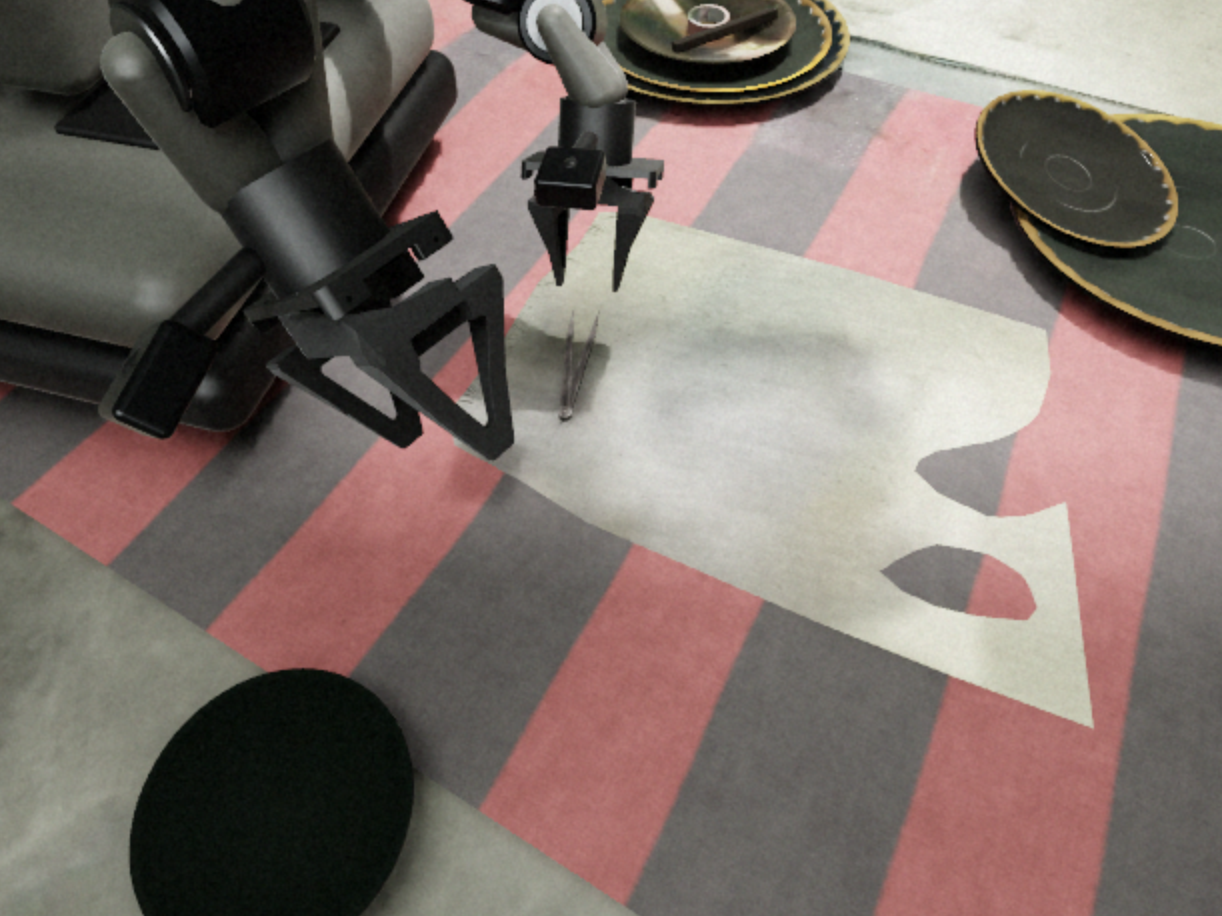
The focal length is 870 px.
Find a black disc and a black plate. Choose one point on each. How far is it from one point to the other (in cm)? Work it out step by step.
Black disc: pixel (333, 779), depth ≈ 54.1 cm
Black plate: pixel (1037, 151), depth ≈ 88.4 cm
Gap in the image plane ≈ 78.7 cm
Depth gap = 88.4 - 54.1 = 34.3 cm
Straight-line distance = sqrt(gap in the image plane^2 + depth gap^2) = sqrt(78.7^2 + 34.3^2) = 85.8 cm
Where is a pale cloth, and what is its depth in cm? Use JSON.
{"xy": [815, 415], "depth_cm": 72.1}
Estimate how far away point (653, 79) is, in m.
1.03
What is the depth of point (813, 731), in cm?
55.8
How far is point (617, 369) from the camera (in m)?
0.76
